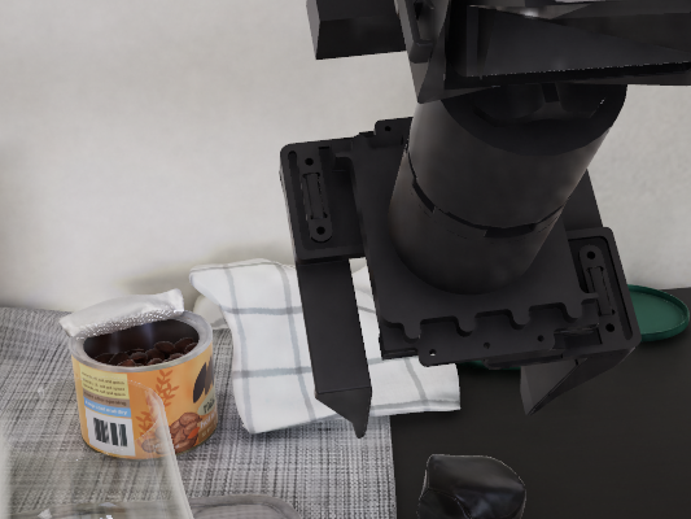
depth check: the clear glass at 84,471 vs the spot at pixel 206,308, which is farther The spot at pixel 206,308.
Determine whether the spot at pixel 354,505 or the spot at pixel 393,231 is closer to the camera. The spot at pixel 393,231.
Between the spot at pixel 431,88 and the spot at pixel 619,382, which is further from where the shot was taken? The spot at pixel 619,382.
